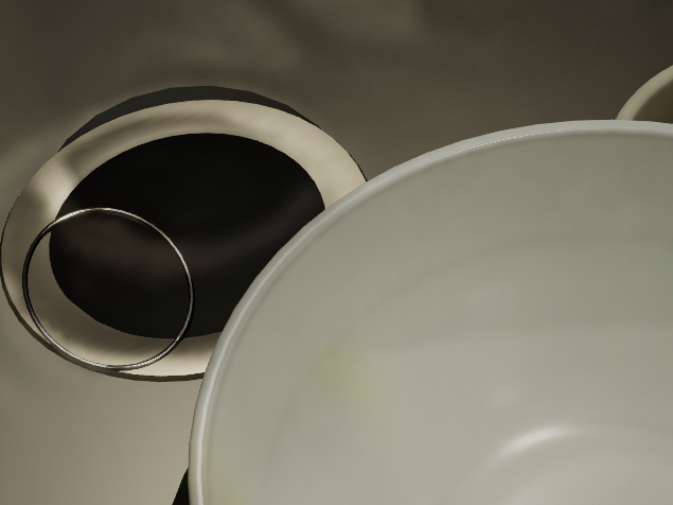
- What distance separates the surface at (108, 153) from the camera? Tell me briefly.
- Its depth is about 0.598 metres.
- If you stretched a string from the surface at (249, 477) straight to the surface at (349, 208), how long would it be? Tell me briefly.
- I'd say 0.055 metres.
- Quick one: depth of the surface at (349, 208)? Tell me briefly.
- Maybe 0.392 metres.
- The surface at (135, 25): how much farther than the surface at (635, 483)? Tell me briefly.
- 0.223 metres more distance.
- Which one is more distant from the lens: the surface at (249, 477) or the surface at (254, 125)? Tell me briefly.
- It's the surface at (254, 125).
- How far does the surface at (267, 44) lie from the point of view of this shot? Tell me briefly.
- 0.625 metres or so.
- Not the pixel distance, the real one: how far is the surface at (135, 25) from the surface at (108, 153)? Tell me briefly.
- About 0.053 metres apart.
